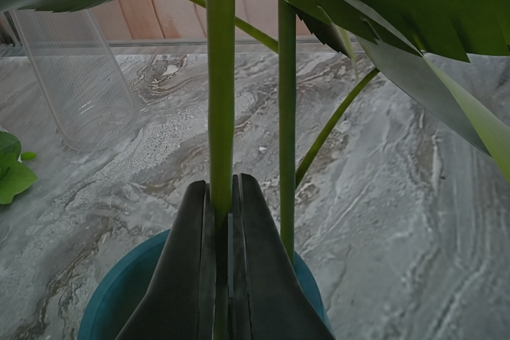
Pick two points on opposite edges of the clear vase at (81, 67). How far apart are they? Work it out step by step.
Actual span ≈ 7.8 cm
Edges: (39, 87), (113, 54)
Span in the image = √((113 − 39)² + (87 − 54)²) = 81 px
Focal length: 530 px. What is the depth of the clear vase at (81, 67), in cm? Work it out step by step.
Distance from the camera = focal length × actual span / span in the image = 530 × 7.8 / 81 = 51.0 cm
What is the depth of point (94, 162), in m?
0.547
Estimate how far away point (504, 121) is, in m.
0.477
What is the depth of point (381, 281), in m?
0.381
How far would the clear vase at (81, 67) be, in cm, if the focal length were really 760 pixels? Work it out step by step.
Distance from the camera = focal length × actual span / span in the image = 760 × 7.8 / 81 = 73.2 cm
